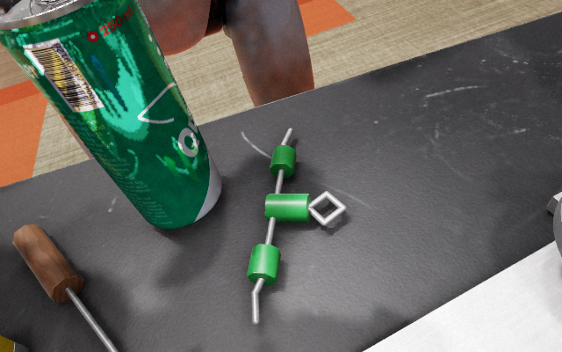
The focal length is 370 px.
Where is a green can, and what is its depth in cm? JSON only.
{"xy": [86, 59], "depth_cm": 13.1}
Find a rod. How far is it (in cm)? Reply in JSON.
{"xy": [267, 275], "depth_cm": 17.4}
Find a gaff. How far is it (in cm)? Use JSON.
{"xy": [52, 260], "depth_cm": 20.0}
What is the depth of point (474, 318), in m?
0.146
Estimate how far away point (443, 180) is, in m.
0.207
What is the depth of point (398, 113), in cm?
24.9
